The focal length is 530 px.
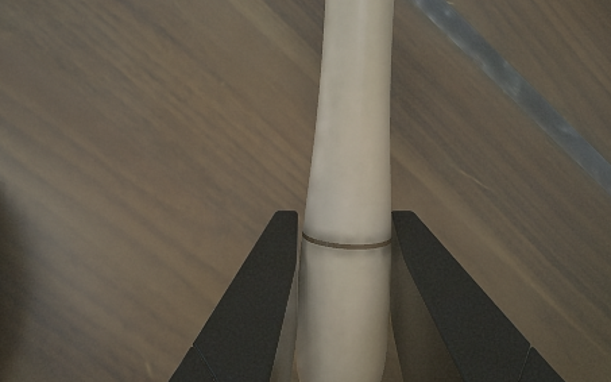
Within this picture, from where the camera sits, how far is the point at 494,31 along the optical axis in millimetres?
303

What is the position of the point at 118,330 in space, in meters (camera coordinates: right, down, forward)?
(-0.071, 0.052, 0.198)

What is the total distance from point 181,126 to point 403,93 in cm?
11.6

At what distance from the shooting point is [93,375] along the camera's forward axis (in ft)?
0.632

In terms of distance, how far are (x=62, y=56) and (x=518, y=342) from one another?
20.3 centimetres

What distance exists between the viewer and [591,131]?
31.8 centimetres

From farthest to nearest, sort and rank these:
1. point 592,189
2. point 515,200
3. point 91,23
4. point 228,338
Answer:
point 592,189 → point 515,200 → point 91,23 → point 228,338

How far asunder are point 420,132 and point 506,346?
0.694 feet

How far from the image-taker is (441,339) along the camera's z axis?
0.069 meters

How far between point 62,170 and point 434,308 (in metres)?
0.172

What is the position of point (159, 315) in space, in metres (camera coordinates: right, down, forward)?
(-0.057, 0.048, 0.205)

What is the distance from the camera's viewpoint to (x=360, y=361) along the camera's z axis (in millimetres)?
91

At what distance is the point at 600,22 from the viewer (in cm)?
34.2

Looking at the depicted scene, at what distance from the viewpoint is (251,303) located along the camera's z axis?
0.240 ft

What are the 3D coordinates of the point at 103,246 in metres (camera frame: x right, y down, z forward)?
(-0.078, 0.021, 0.202)

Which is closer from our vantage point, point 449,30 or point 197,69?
point 197,69

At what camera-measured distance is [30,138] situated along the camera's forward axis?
0.199 meters

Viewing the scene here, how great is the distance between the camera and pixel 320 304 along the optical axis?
0.090 metres

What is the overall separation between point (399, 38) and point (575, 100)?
124 millimetres

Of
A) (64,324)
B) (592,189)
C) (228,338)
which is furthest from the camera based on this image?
(592,189)

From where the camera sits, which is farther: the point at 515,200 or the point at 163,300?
the point at 515,200

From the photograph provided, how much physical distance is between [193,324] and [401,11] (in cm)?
19.1

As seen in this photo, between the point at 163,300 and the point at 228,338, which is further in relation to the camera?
the point at 163,300
